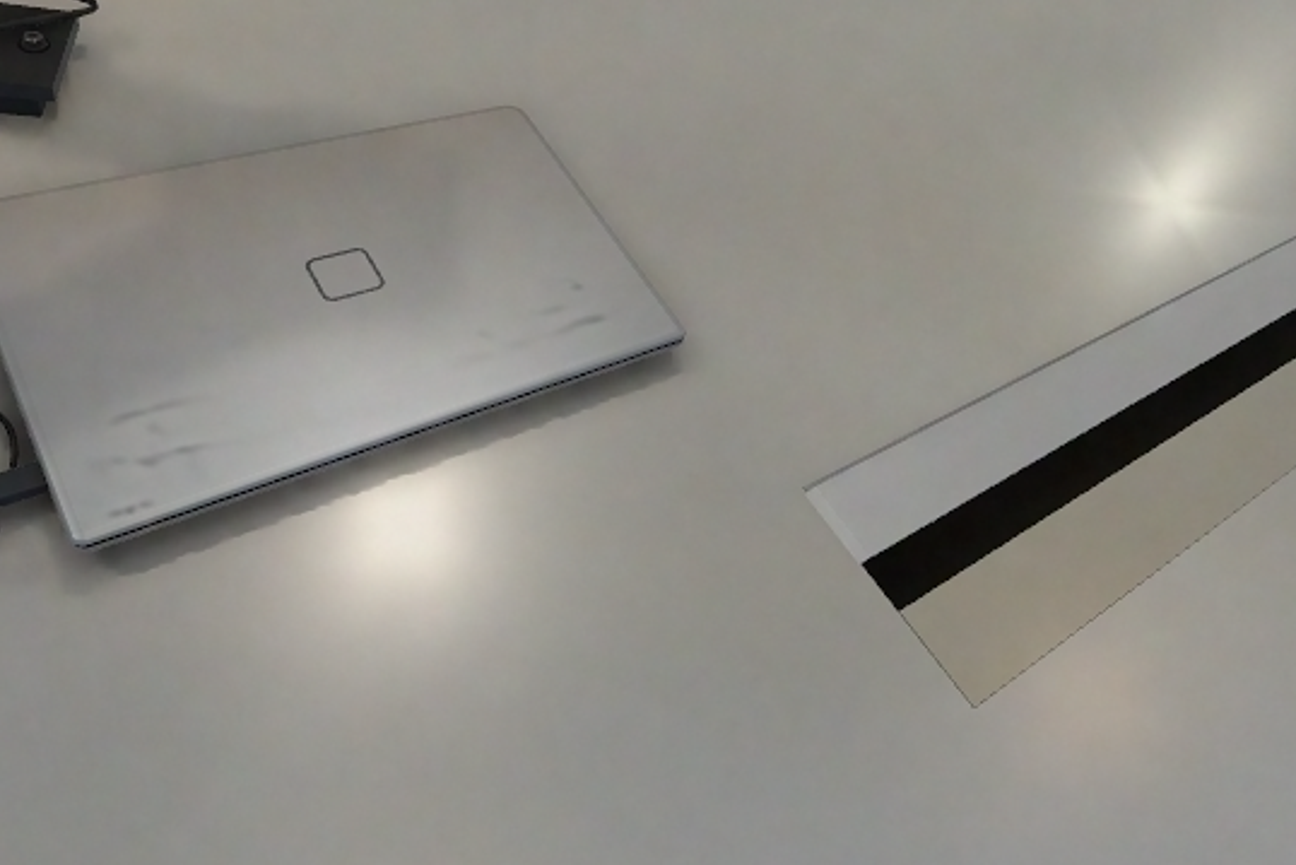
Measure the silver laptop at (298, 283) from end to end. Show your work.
Real size ≈ 32.5 cm
Edges: (9, 385), (579, 185)
Size in the image = √((579 − 9)² + (385 − 185)²) = 604 px
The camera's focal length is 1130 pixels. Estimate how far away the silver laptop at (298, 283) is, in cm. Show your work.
Depth = focal length × real size / size in the image = 1130 × 32.5 / 604 = 60.8 cm
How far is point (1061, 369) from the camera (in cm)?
77.5
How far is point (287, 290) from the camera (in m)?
0.61
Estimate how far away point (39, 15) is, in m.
0.68
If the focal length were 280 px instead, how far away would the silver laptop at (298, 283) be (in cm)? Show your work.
Depth = focal length × real size / size in the image = 280 × 32.5 / 604 = 15.1 cm
